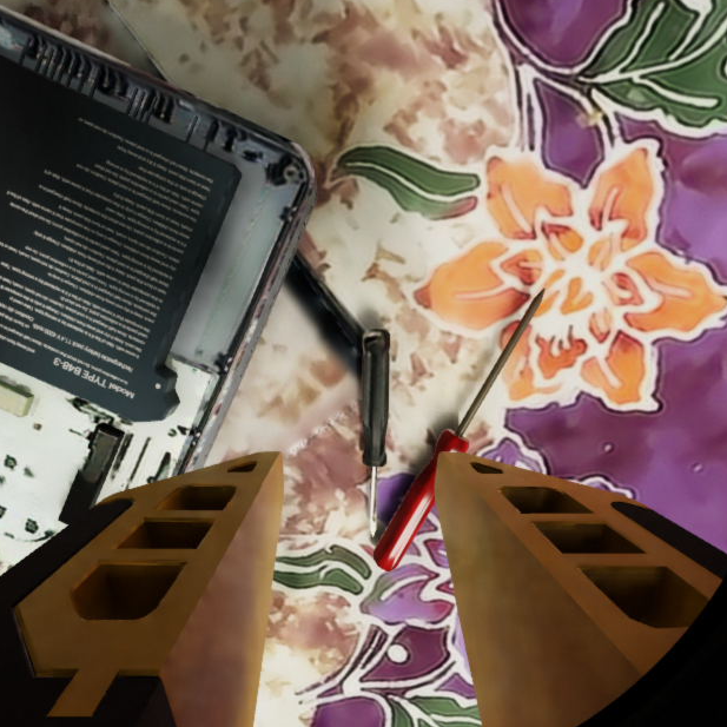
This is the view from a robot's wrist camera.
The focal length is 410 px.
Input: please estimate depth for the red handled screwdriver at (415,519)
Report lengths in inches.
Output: 6.2 in
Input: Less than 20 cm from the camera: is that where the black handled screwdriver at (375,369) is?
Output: yes
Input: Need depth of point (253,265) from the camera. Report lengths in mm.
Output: 131 mm
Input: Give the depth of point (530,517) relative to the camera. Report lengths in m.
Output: 0.066 m
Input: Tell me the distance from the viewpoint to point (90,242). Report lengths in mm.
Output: 118 mm
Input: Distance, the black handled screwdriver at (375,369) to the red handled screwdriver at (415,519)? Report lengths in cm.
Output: 5.7 cm
